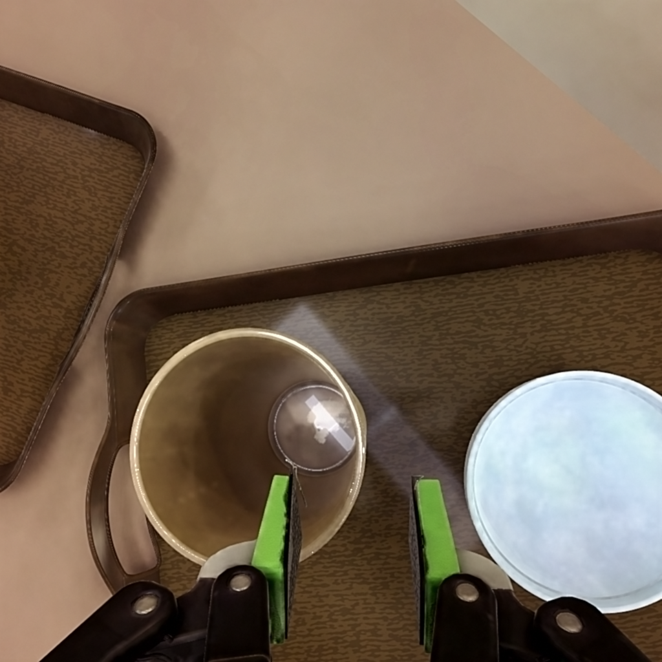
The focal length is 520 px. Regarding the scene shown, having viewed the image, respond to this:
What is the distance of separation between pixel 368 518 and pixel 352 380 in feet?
0.29

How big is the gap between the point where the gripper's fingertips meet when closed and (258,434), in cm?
17.4

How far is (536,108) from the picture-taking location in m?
0.36

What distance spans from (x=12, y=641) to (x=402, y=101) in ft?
1.52

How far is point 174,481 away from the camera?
0.21 meters

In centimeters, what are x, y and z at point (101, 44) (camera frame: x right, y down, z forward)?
(-18.1, -22.5, 41.0)

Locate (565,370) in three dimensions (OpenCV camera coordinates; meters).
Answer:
(0.148, 0.025, 0.329)

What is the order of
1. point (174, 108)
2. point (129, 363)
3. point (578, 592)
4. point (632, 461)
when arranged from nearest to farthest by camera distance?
1. point (578, 592)
2. point (632, 461)
3. point (129, 363)
4. point (174, 108)

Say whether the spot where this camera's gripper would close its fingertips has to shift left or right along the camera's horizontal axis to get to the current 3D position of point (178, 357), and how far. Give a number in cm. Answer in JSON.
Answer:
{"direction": "left", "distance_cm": 6.5}

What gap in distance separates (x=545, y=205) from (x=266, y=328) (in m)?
0.20

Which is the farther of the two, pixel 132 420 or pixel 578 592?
pixel 132 420

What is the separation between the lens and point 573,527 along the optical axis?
0.29 metres

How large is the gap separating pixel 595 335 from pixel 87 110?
1.262ft

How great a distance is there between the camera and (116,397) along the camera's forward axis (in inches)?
13.59

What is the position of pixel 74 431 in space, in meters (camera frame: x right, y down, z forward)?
(-0.184, 0.072, 0.372)

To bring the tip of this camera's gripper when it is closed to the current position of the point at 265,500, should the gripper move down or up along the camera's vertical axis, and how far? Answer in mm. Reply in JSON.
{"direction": "down", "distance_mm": 33}

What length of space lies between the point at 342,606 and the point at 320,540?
0.18 meters

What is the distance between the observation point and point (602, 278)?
0.33m

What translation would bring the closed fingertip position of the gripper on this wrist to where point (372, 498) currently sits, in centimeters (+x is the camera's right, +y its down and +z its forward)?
(1.9, 5.5, 18.0)

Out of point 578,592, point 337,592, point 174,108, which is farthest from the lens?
point 174,108

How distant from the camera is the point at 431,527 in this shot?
12.9 centimetres

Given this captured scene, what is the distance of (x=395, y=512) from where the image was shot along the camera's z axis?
33.2cm

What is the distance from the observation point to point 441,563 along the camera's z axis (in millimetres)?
117

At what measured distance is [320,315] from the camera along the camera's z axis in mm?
355

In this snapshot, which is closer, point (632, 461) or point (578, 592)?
point (578, 592)

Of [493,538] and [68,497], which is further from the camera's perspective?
[68,497]

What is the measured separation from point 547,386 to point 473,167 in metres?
0.17
